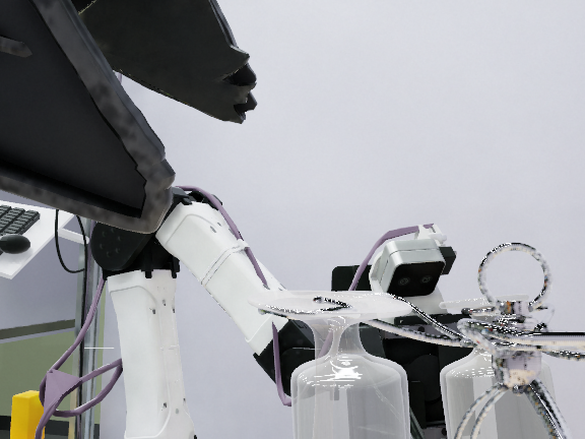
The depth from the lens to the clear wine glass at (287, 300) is 30 centimetres.
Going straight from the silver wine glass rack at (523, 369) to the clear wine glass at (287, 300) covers 12 centimetres.
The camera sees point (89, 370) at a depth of 107 centimetres.
